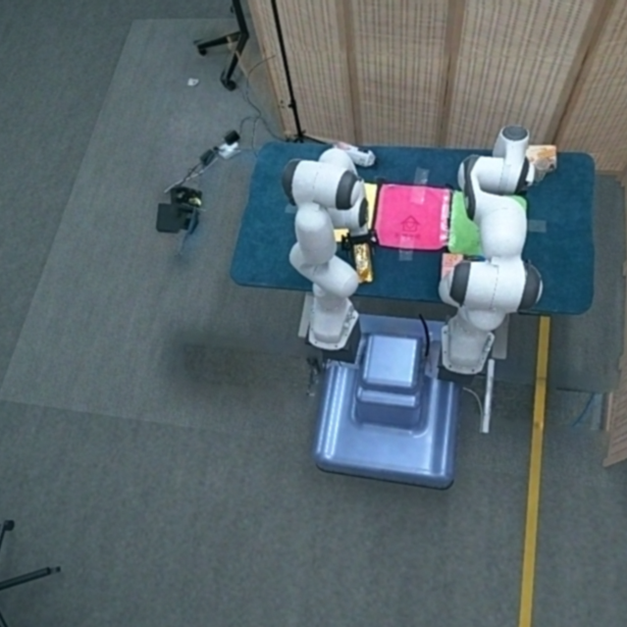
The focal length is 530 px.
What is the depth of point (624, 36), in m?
2.116
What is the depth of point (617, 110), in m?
2.442
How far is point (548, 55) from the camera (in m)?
2.217
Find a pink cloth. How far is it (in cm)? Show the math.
Pixel: (415, 210)
Opposite edges: (377, 212), (449, 217)
Apparent size = √((449 − 377)² + (217 − 212)²) = 72 px
True size ≈ 28.6 cm
Depth = focal length × true size ÷ apparent size = 530 × 28.6 ÷ 72 = 210.5 cm
